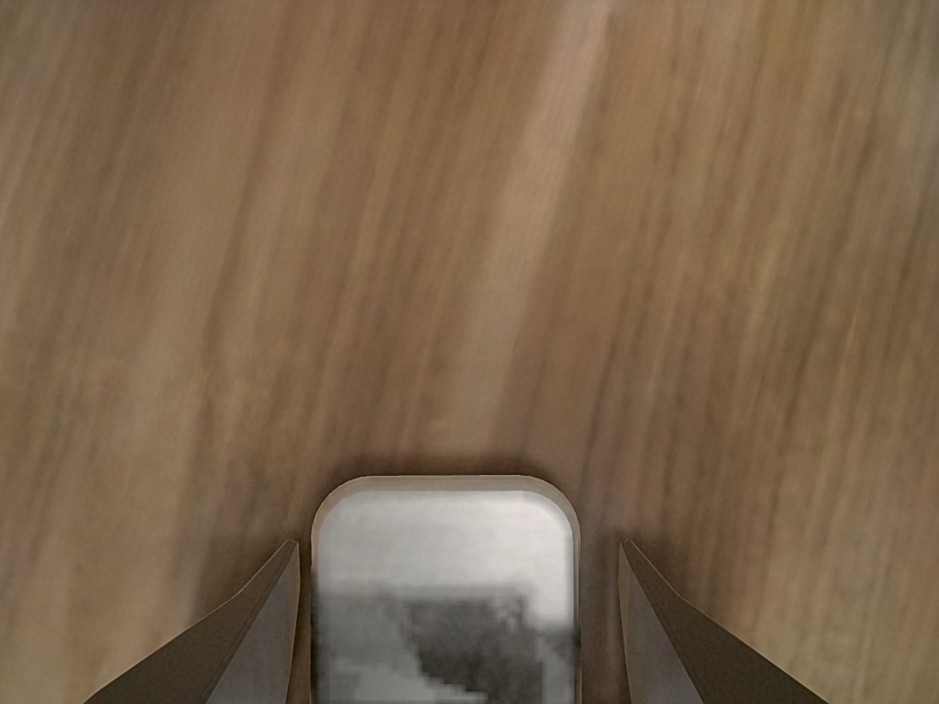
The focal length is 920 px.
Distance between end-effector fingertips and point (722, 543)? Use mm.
63
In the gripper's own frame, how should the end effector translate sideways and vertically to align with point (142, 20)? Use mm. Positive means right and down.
(-77, -125)
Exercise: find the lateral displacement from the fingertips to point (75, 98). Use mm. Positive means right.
-93
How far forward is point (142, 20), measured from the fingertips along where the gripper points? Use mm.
37
